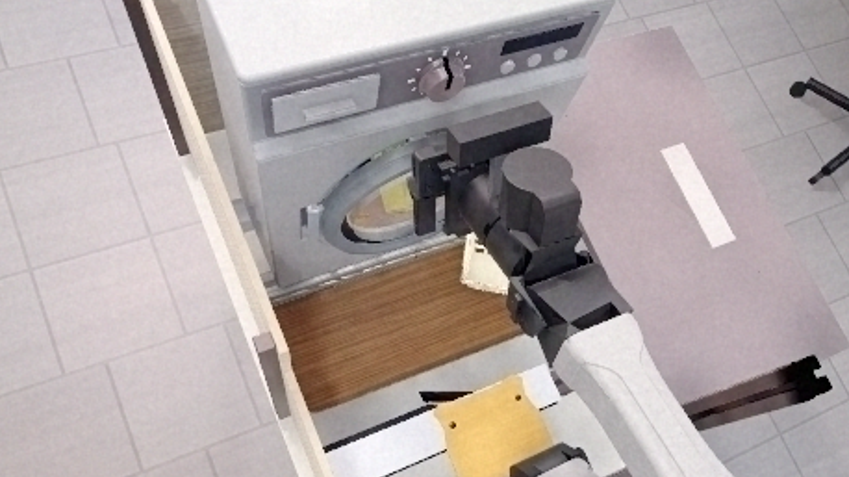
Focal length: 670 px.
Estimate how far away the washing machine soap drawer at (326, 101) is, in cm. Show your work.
Physical size ~ 9.9 cm
Edges: (272, 115), (377, 89)
Size in the image = sqrt((377 - 272)**2 + (115 - 89)**2) = 108 px
Distance = focal length * physical size / size in the image = 670 * 9.9 / 108 = 61.4 cm
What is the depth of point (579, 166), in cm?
131.9
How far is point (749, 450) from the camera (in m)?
2.044
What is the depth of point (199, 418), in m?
1.739
